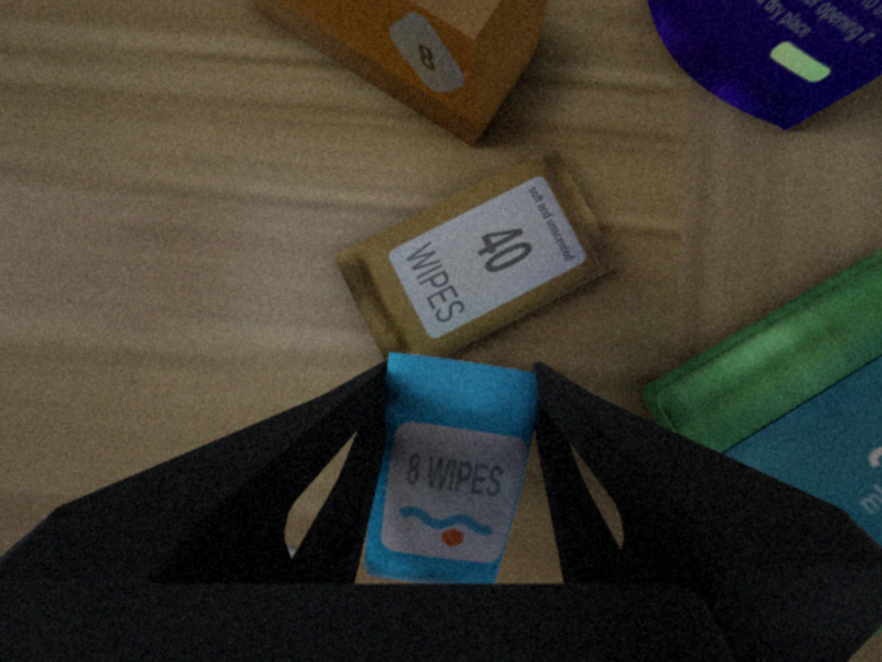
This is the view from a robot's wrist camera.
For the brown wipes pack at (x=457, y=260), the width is 0.069m.
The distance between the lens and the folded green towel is 0.162m.
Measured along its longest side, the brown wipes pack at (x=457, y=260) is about 0.134m.
